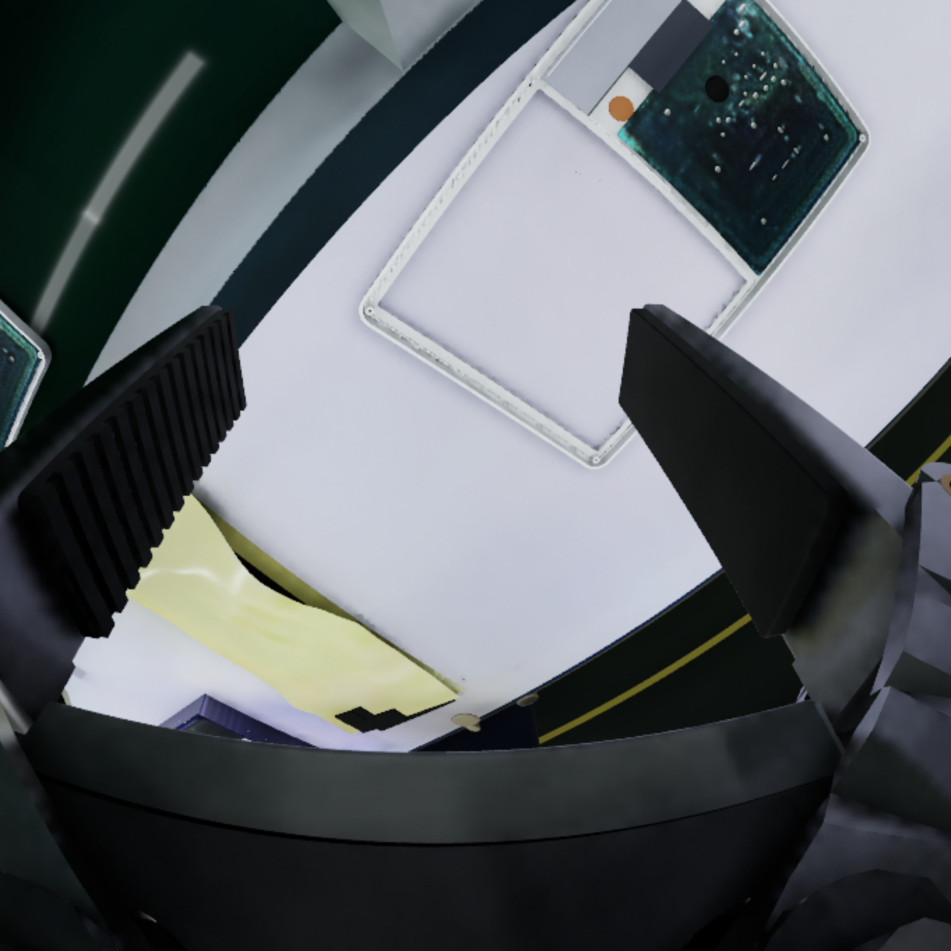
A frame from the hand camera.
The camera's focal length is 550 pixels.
EE-frame delta to the yellow sheet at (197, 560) = left by 16.0 cm; down by 20.6 cm; forward by 15.0 cm
TCP lateral offset to the point at (124, 90) = left by 16.1 cm
sideways move to the point at (77, 267) = left by 20.8 cm
depth of the point at (124, 90) = 22.2 cm
